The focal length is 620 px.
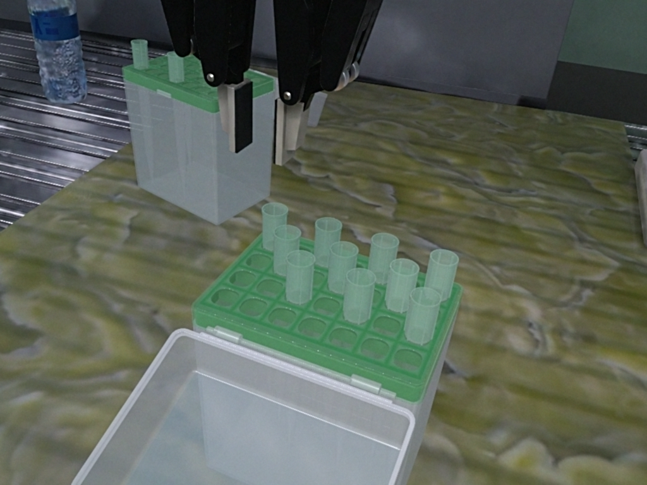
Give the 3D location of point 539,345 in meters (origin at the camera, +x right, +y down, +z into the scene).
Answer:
(0.175, 0.084, 0.506)

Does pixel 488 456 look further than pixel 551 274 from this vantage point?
No

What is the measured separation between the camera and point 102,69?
969 mm

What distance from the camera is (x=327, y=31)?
10.89 inches

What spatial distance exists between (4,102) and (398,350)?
752mm

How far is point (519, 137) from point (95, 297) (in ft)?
1.97

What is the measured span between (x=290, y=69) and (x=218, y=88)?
52 mm

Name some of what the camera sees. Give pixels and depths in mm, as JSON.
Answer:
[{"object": "clear water bottle", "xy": [57, 76], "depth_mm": 818}]

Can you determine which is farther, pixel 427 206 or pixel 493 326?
pixel 427 206

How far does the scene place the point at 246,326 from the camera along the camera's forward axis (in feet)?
1.01

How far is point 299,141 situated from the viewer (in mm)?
326

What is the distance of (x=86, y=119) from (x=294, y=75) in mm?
604

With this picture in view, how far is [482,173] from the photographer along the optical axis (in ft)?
2.48

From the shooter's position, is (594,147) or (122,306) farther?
(594,147)

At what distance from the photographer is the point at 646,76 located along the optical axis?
1.33 metres

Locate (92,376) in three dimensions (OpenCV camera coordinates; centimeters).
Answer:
(-16.5, 9.6, 44.6)

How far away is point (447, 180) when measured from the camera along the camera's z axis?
735 millimetres

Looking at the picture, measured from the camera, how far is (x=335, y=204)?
67.1 centimetres
